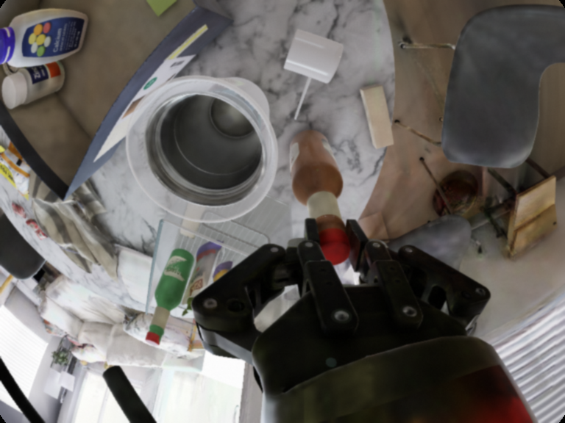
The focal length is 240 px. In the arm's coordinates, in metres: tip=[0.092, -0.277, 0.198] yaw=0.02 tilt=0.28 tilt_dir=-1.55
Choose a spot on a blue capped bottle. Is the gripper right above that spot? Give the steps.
Blue capped bottle: at (69, 46)
Where the gripper would land: (312, 148)
Gap right in the picture ≈ -0.311 m
Gap up in the picture ≈ 0.176 m
Picture right, in the arm's axes = (cos(yaw), sin(yaw)) = (cos(0.02), sin(0.02)) = (1.000, 0.020)
Picture up, in the arm's axes = (-sin(yaw), cos(yaw)) = (-0.020, 1.000)
Move = gap right * picture right + gap up * picture up = -0.311 * (1.000, 0.020) + 0.176 * (-0.020, 1.000) = (-0.315, 0.170) m
Target = tip + move = (0.092, -0.277) + (-0.315, 0.170) = (-0.223, -0.107) m
Distance to move = sqrt((-0.315)^2 + 0.170^2) = 0.358 m
Lined up (within 0.02 m)? 0.358 >= 0.02, so no
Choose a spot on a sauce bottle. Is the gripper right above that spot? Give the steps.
Sauce bottle: at (307, 154)
Where the gripper would land: (312, 148)
Gap right in the picture ≈ -0.013 m
Gap up in the picture ≈ 0.022 m (measured in the arm's xy plane; from this camera angle, the point appears below the landing spot)
Picture right, in the arm's axes = (cos(yaw), sin(yaw)) = (cos(0.02), sin(0.02)) = (1.000, 0.020)
Picture up, in the arm's axes = (-sin(yaw), cos(yaw)) = (-0.020, 1.000)
Move = gap right * picture right + gap up * picture up = -0.013 * (1.000, 0.020) + 0.022 * (-0.020, 1.000) = (-0.013, 0.022) m
Target = tip + move = (0.092, -0.277) + (-0.013, 0.022) = (0.079, -0.255) m
Distance to move = sqrt((-0.013)^2 + 0.022^2) = 0.026 m
Lined up (within 0.02 m)? 0.026 >= 0.02, so no
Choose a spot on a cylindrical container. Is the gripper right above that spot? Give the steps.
Cylindrical container: at (218, 139)
Where the gripper would land: (312, 148)
Gap right in the picture ≈ -0.113 m
Gap up in the picture ≈ 0.018 m
Picture right, in the arm's axes = (cos(yaw), sin(yaw)) = (cos(0.02), sin(0.02)) = (1.000, 0.020)
Picture up, in the arm's axes = (-sin(yaw), cos(yaw)) = (-0.020, 1.000)
Move = gap right * picture right + gap up * picture up = -0.113 * (1.000, 0.020) + 0.018 * (-0.020, 1.000) = (-0.113, 0.016) m
Target = tip + move = (0.092, -0.277) + (-0.113, 0.016) = (-0.021, -0.261) m
Distance to move = sqrt((-0.113)^2 + 0.016^2) = 0.114 m
Lined up (within 0.02 m)? 0.114 >= 0.02, so no
